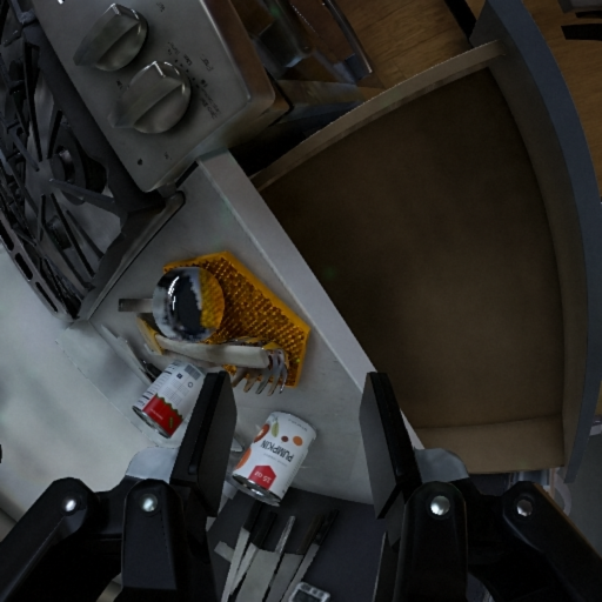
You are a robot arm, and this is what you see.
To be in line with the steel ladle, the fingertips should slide 0.090 metres to the left.
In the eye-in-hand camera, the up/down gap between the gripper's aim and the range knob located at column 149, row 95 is 0.114 metres up.
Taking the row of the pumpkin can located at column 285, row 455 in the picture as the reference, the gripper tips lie above it.
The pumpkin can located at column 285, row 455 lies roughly 0.305 metres from the fingertips.
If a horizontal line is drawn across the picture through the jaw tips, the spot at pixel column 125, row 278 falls above it.
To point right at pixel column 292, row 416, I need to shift 0.010 metres to the left and 0.250 metres down.
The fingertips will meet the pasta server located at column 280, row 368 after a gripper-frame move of 0.018 metres to the left, 0.123 metres down and 0.154 metres forward.
